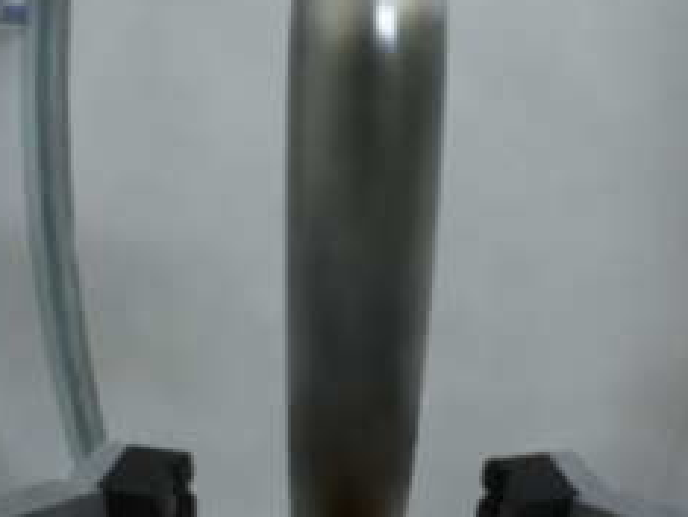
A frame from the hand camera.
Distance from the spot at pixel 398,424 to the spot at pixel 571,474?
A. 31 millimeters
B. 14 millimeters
A.
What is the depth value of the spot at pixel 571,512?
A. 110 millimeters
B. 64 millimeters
B.
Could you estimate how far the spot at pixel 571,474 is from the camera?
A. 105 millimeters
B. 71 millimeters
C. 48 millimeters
B.
